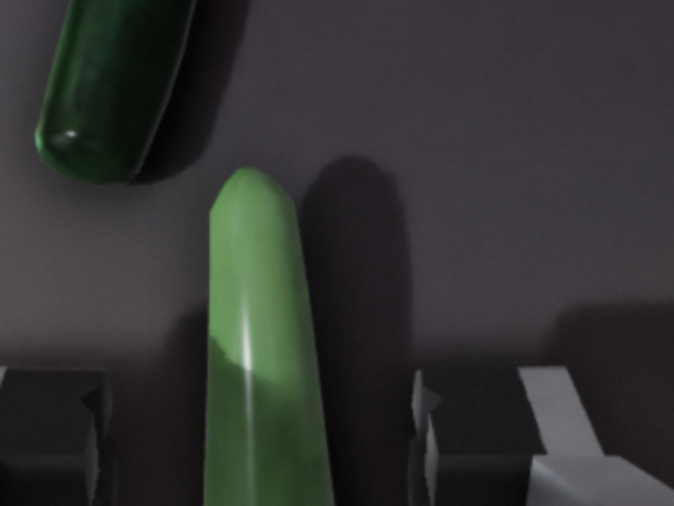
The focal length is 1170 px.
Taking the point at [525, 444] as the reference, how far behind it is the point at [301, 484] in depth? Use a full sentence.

Along the optical axis, the point at [301, 484] lies beyond the point at [525, 444] by 0.9in.

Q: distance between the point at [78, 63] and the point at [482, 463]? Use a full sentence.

distance from the point at [78, 63] to the point at [482, 463] is roughly 2.6in

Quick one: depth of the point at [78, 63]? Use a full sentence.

The point at [78, 63] has a depth from the camera of 5.2in.

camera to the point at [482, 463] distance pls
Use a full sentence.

The point at [482, 463] is at a depth of 4.0in.

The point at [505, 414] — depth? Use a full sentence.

The point at [505, 414] is at a depth of 4.2in.

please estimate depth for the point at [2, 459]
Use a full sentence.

The distance from the camera to the point at [2, 459] comes out to 3.9in.

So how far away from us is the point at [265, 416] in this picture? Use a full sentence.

From where the picture was taken, the point at [265, 416] is about 4.9in away.

